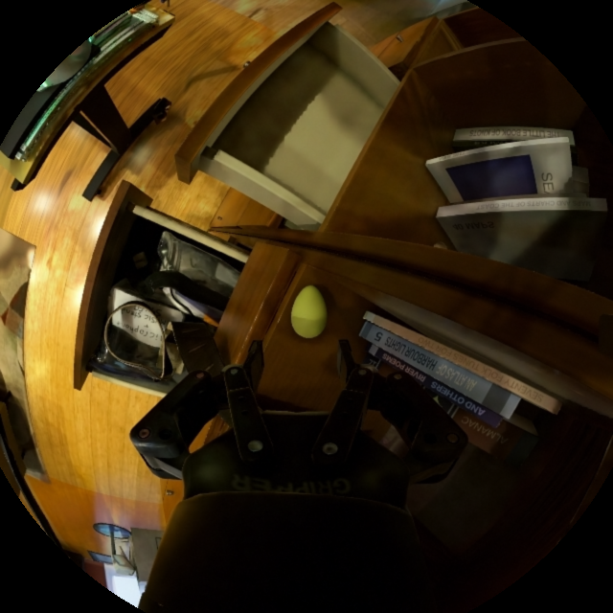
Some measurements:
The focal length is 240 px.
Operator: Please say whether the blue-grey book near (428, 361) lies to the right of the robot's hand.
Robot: Yes
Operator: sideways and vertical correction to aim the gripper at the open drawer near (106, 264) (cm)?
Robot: Left 31 centimeters, up 6 centimeters
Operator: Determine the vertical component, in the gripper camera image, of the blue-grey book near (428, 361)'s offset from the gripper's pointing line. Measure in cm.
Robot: Down 4 centimeters
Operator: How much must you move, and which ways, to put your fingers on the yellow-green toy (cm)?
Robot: Right 0 centimeters, up 0 centimeters, forward 6 centimeters
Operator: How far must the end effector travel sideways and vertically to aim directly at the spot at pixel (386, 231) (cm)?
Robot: Right 11 centimeters, up 9 centimeters
